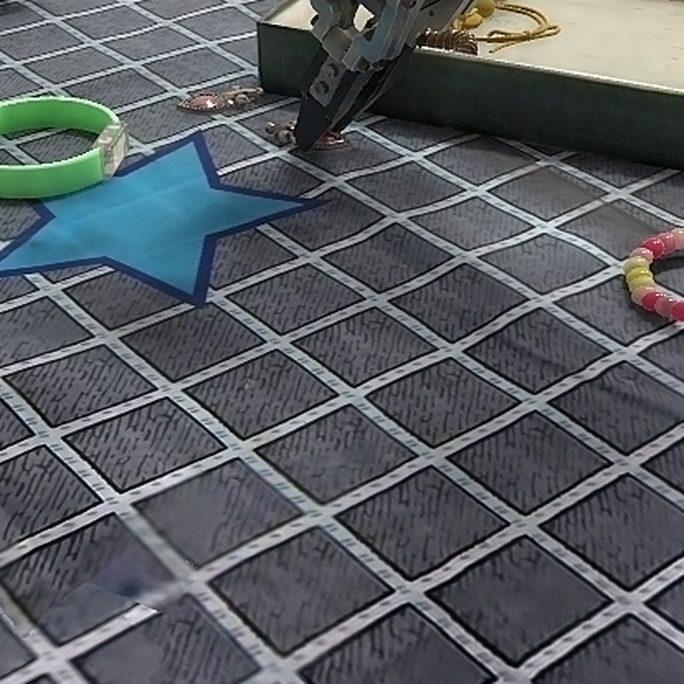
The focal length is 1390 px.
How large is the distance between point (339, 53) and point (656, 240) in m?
0.138

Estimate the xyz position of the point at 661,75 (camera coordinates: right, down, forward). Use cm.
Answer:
(15.1, -12.6, 64.7)

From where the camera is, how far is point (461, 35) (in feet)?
2.138

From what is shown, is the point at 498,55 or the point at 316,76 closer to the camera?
the point at 316,76

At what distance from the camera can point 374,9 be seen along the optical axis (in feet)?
1.629

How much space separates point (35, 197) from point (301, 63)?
141 millimetres

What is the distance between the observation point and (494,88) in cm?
58.8

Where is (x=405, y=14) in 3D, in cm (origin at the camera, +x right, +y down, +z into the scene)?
(2.3, -12.0, 50.0)

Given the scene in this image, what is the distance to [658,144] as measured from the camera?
572 mm

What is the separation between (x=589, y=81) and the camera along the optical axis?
1.866 ft

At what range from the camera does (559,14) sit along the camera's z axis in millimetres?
715

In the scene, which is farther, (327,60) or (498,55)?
(498,55)

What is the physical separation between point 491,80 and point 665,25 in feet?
0.538

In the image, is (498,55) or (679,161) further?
(498,55)

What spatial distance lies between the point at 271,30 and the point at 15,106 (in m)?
0.117

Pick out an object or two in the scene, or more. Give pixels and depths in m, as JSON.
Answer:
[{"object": "pink yellow bead bracelet", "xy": [641, 256], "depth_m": 0.502}, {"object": "green bangle", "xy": [80, 113], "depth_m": 0.604}, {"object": "yellow hair tie", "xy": [468, 22], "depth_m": 0.693}]

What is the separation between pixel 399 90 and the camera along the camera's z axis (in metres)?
0.608

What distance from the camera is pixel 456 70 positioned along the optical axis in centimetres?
59.1
